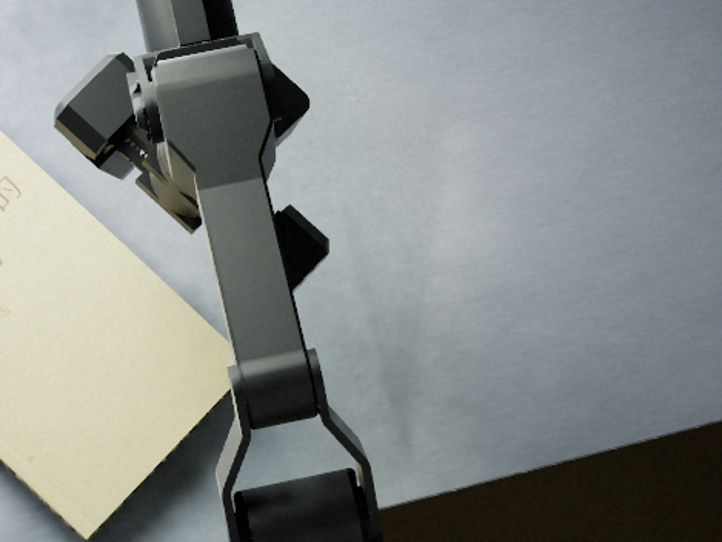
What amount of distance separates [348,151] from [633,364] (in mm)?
243

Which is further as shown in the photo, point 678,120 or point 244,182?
point 678,120

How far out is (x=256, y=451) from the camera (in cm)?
200.4

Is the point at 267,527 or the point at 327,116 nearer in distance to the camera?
the point at 267,527

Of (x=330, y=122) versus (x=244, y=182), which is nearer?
(x=244, y=182)

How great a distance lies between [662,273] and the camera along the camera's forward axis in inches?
80.21

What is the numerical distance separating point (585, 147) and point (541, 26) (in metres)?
0.089

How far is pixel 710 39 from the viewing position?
6.761 ft

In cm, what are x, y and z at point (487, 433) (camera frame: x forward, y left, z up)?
(201.6, -8.6, -11.0)

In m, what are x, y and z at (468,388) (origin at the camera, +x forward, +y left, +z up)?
(2.019, -0.073, -0.080)

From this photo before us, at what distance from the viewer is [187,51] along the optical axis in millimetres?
1726

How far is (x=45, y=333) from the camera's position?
6.481 feet

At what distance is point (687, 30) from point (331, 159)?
0.867 ft

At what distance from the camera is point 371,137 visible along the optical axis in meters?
2.037

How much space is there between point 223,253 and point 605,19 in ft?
1.702

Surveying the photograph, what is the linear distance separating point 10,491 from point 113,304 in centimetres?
14.5

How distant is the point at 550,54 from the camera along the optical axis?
2.052m

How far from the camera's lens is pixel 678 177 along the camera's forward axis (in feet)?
6.715

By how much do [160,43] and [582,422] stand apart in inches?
17.64

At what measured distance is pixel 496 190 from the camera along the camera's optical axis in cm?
203.8

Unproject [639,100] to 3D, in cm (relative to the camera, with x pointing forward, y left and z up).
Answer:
(205.2, -19.3, 11.8)
